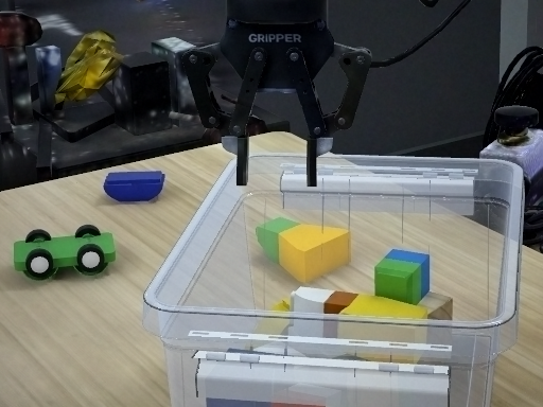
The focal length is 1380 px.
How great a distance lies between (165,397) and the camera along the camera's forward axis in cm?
108.1

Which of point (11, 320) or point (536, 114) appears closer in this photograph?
point (11, 320)

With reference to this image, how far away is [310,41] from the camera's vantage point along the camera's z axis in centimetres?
100.0

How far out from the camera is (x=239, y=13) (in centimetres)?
98.2

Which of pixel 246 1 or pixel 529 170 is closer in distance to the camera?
pixel 246 1

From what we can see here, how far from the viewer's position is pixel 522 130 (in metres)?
1.655

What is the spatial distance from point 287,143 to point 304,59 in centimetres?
65.0

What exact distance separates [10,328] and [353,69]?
16.17 inches

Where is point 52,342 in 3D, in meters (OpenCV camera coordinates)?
(-0.187, 0.119, 1.178)

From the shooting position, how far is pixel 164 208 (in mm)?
1466

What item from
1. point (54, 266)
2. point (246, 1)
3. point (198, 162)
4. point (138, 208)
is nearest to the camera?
point (246, 1)

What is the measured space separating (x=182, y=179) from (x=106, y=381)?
18.51 inches

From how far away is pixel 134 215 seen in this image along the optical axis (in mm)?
1449

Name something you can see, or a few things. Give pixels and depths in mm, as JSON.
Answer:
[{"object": "dark blue toy block", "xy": [155, 181], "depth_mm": 1481}, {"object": "green toy car", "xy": [87, 246], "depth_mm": 1293}]

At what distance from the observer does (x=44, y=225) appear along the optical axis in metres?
1.433

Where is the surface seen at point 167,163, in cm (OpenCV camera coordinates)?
(-12.1, -4.6, 160.0)

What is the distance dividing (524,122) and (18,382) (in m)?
0.767

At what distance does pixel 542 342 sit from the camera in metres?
1.146
